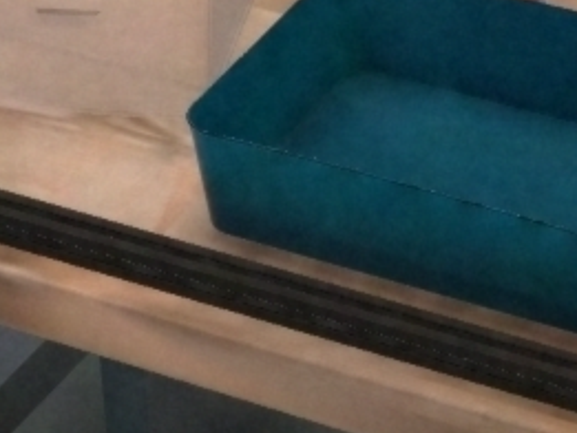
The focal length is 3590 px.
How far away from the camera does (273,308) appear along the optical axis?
1.776 meters

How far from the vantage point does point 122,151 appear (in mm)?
1907

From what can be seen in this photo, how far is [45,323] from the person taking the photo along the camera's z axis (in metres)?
1.829

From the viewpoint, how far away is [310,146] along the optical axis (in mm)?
1900

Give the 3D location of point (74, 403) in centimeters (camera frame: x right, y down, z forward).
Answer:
(-18.4, 16.0, 309.5)

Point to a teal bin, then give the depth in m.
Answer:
[575, 115], 1.906 m

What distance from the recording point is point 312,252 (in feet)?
5.940

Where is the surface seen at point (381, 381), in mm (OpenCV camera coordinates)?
(45, 79, 1734)

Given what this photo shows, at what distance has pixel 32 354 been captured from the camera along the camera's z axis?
260.7 cm

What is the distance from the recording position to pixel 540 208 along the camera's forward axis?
6.052 ft

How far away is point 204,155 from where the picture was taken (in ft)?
5.927
